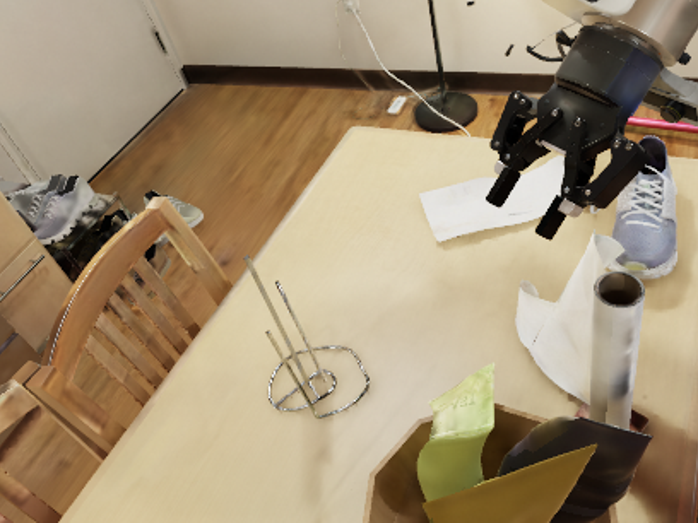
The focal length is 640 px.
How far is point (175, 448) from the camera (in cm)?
90.4
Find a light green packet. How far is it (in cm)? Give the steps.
Location: (457, 458)
Opposite edges: (432, 425), (487, 435)
Size in the image = sqrt((487 - 432)^2 + (435 - 425)^2) = 56 px
Real size: about 5.6 cm
Distance from the camera = focal length * real size / size in the image = 640 * 5.6 / 56 = 64.0 cm
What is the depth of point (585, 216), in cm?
107.4
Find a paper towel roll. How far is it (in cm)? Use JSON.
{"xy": [608, 332], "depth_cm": 62.4}
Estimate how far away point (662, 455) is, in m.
0.761
